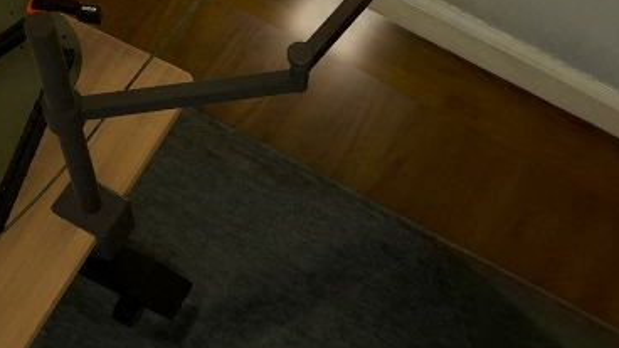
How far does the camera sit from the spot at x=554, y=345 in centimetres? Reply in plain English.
Estimated at 234 centimeters.
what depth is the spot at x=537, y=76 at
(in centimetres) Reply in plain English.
About 251 centimeters.
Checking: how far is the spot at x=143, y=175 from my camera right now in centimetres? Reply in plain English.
Estimated at 246 centimeters.
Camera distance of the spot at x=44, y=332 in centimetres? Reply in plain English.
Its depth is about 232 centimeters.
